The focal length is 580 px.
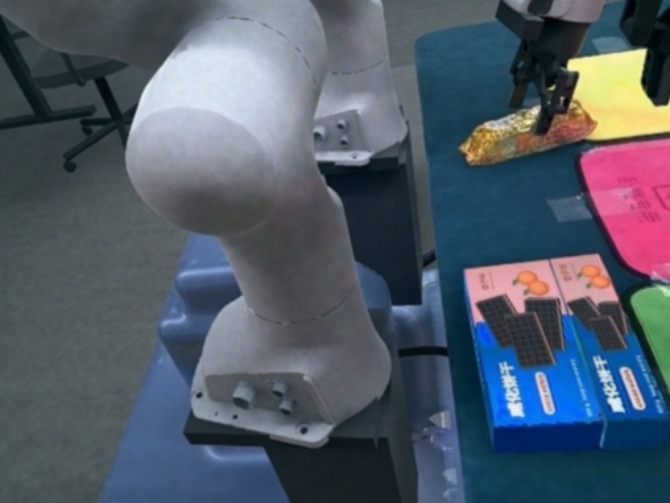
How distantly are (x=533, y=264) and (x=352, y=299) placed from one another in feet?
0.826

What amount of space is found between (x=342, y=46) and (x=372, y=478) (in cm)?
59.2

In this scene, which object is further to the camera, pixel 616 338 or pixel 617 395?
pixel 616 338

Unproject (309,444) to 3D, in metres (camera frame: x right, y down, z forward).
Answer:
(-0.026, 0.190, 0.566)

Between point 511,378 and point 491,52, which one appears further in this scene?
point 491,52

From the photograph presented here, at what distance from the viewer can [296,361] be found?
1.748 feet

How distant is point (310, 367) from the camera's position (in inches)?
20.89

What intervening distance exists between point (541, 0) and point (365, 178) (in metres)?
0.373

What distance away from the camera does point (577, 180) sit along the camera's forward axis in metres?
0.835

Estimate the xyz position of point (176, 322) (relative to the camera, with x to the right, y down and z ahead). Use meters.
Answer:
(-0.231, 0.104, 0.830)

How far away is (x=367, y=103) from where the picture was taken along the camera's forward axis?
90.1 centimetres

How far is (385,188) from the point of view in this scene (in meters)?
0.989

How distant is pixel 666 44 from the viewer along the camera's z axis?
1.169ft

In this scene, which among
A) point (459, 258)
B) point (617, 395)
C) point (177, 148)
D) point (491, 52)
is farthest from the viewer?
point (491, 52)

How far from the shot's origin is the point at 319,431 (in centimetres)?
57.0

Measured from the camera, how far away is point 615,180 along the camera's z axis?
81.5cm

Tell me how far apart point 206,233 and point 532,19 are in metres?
0.595
